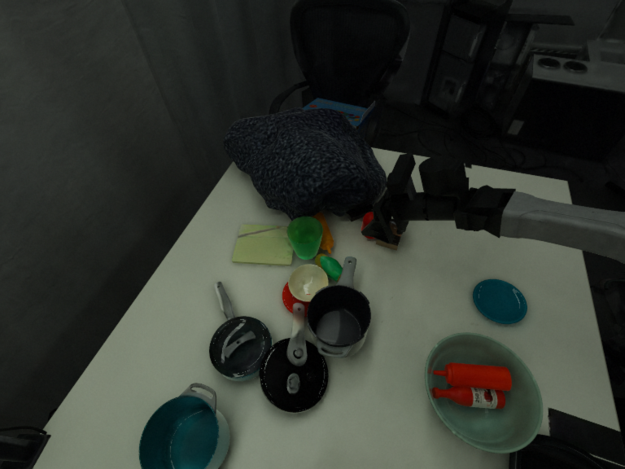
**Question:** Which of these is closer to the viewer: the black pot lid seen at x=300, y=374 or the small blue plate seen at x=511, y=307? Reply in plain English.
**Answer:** The black pot lid sits closer.

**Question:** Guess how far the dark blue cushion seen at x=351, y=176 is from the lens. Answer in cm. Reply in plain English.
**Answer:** I'd estimate 67.1 centimetres.

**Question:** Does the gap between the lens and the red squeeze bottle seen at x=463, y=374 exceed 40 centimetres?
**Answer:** Yes.

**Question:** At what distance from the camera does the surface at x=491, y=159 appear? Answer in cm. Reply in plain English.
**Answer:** 207.7 centimetres or so.

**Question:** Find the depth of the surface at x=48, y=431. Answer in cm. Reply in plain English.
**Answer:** That's 54.7 centimetres.

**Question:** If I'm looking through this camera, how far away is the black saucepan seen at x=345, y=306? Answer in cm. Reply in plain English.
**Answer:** It's about 65.9 centimetres away.

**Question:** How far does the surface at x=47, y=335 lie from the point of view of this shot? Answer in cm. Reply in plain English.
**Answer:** It's about 79.0 centimetres away.

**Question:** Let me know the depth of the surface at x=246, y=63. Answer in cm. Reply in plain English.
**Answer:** 149.3 centimetres or so.

